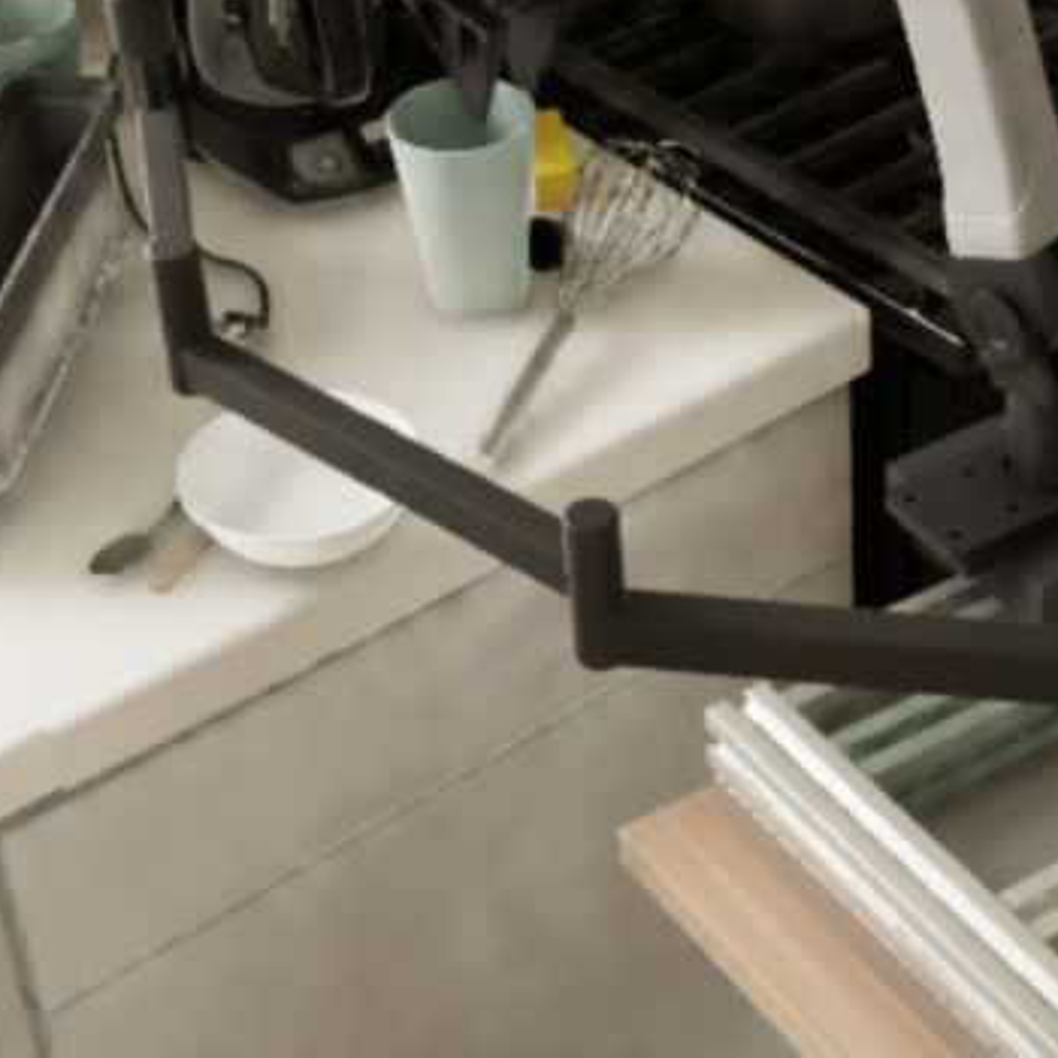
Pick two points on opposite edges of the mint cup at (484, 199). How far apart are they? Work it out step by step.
True span ≈ 7.4 cm
Endpoints: (408, 199), (532, 199)
Span in the image = 532 - 408 = 124 px
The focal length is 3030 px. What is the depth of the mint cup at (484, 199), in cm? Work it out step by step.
Depth = focal length · true span / span in the image = 3030 · 7.4 / 124 = 180.8 cm
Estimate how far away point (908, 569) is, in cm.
196.5
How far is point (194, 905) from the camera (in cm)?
169.0
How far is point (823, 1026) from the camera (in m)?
1.517
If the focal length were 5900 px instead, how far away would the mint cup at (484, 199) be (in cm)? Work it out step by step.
Depth = focal length · true span / span in the image = 5900 · 7.4 / 124 = 352.1 cm
